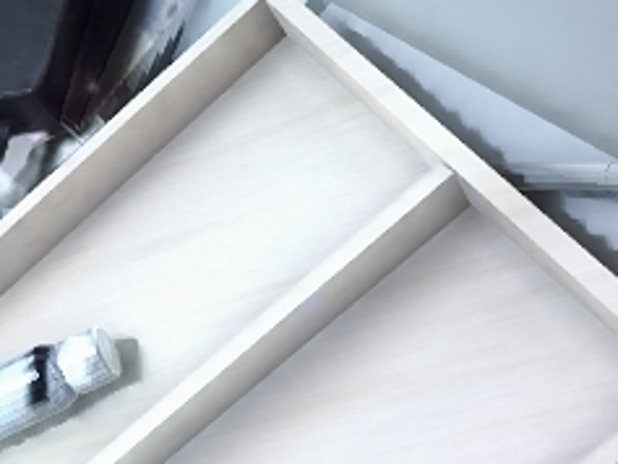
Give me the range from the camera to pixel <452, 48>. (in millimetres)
1326
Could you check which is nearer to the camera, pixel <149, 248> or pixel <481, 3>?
pixel <149, 248>
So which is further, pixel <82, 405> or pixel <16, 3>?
pixel <16, 3>
